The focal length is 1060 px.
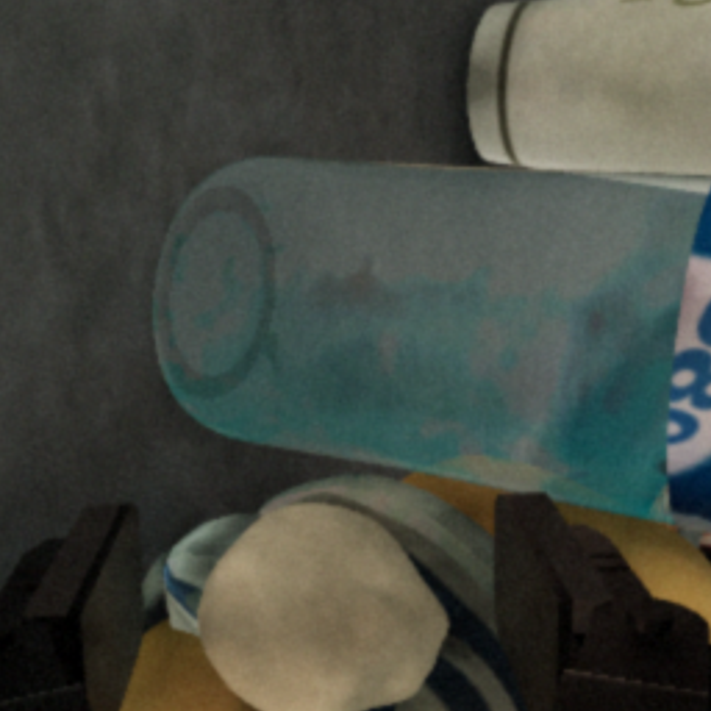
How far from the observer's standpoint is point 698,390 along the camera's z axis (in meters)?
0.156

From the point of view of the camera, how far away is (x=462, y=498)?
0.212 metres

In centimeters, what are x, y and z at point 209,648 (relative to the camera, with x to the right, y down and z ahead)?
(-1.9, 3.8, 13.9)

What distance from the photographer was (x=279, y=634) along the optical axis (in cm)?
13.7

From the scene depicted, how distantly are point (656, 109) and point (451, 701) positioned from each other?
0.677ft

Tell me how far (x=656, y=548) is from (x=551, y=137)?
0.527ft

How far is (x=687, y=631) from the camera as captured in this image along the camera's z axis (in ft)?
0.364

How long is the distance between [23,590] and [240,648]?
2.8 cm

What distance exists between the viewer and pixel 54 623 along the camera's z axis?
4.64 inches

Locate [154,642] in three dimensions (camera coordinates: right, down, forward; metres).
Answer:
(-0.033, 0.047, 0.177)

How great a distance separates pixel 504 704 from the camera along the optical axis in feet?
0.530

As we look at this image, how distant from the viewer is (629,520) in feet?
0.700

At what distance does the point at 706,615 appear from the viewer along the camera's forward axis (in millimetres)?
205

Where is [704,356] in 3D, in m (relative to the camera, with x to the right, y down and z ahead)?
(0.050, 0.000, 0.155)

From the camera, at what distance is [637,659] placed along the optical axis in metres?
0.106
